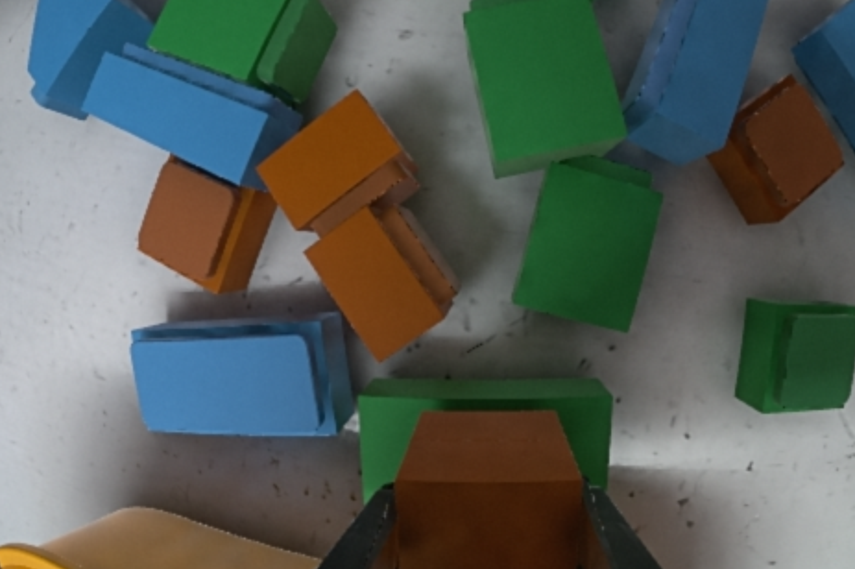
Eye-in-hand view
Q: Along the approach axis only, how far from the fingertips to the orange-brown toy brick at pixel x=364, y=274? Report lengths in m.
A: Something like 0.039 m.
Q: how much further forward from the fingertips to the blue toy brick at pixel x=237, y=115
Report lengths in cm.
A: 5.5 cm along the approach axis.
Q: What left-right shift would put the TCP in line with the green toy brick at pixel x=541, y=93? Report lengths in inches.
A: It comes to 0.5 in to the right.
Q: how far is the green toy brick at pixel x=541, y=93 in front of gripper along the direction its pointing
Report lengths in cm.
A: Around 5.6 cm to go.
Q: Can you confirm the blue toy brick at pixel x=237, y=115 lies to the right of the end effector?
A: No.
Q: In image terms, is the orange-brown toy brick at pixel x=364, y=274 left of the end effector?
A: Yes.
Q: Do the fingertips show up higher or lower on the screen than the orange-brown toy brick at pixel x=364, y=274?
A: The fingertips are lower in the image.
